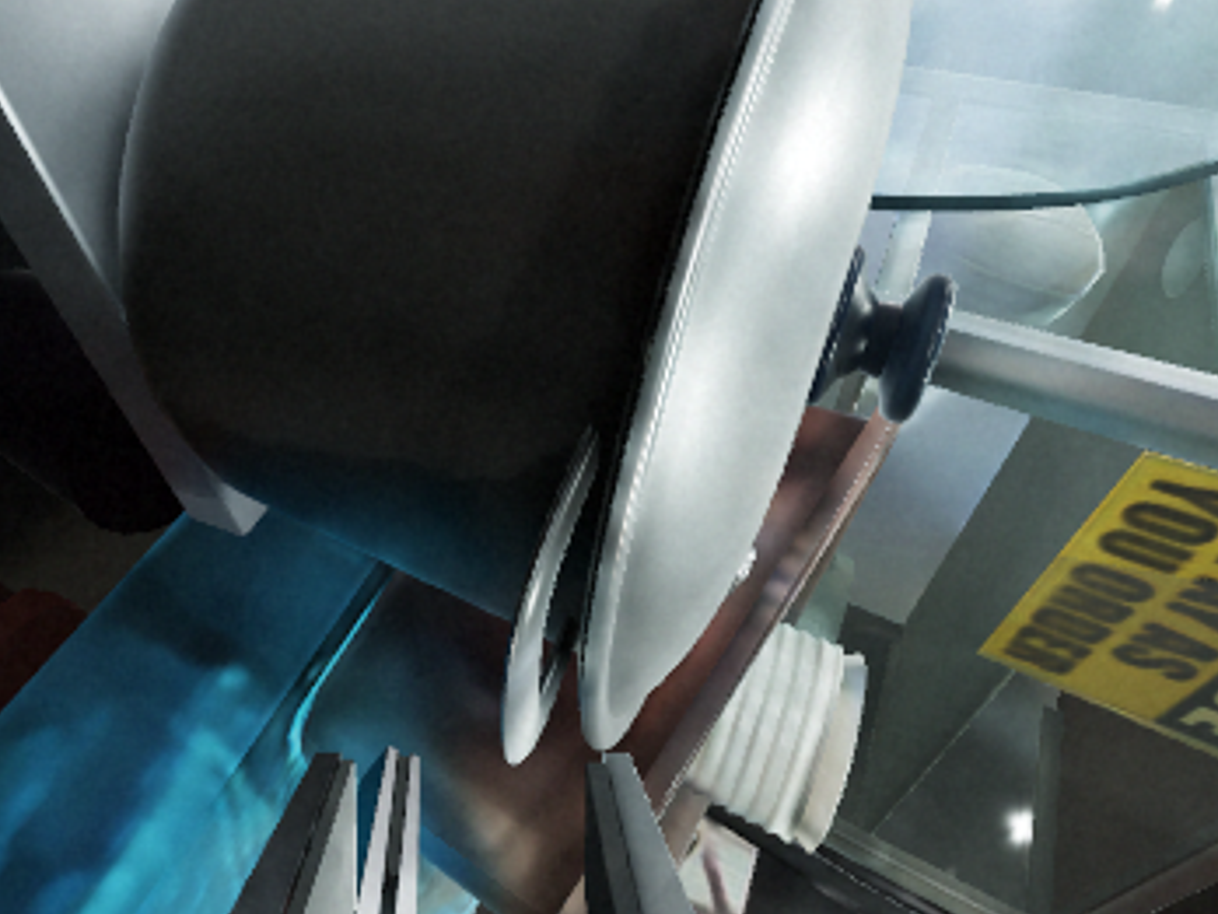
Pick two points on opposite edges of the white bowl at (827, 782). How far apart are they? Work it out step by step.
Real size ≈ 14.6 cm
Edges: (808, 850), (862, 658)
Size in pixels = √((862 − 808)² + (850 − 658)²) = 199 px
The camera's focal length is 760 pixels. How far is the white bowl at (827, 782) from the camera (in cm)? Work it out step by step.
Depth = focal length × real size / size in pixels = 760 × 14.6 / 199 = 55.8 cm
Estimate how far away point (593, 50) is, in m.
0.18
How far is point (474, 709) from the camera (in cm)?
38.9
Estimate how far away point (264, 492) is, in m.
0.28
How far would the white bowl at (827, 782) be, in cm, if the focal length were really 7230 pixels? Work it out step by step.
Depth = focal length × real size / size in pixels = 7230 × 14.6 / 199 = 530.4 cm
